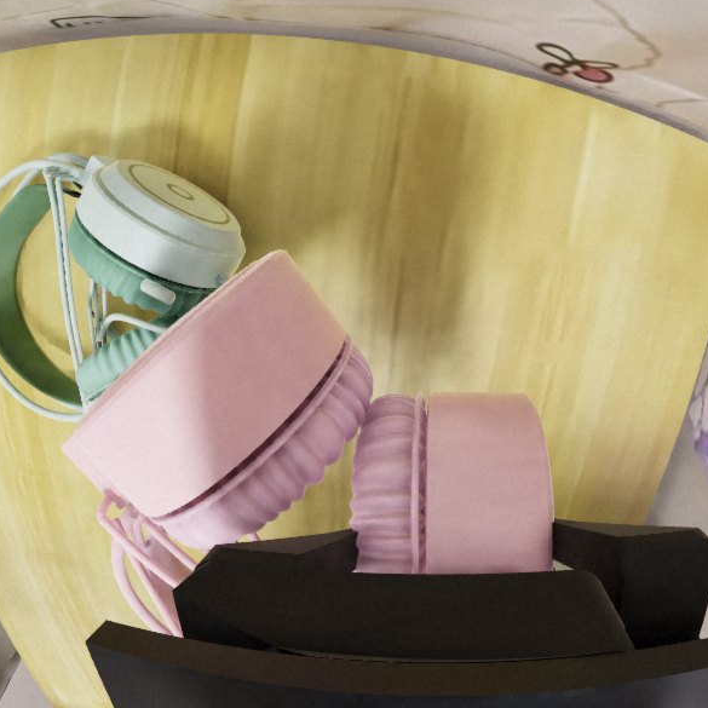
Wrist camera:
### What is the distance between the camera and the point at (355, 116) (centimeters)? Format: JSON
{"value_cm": 27.4}

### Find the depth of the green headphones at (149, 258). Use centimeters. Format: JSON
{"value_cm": 21.1}

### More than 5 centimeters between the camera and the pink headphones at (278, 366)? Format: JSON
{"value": true}

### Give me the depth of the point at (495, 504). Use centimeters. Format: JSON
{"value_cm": 11.4}

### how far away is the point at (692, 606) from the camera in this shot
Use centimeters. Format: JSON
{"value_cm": 6.5}

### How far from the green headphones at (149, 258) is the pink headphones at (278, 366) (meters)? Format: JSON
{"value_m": 0.129}

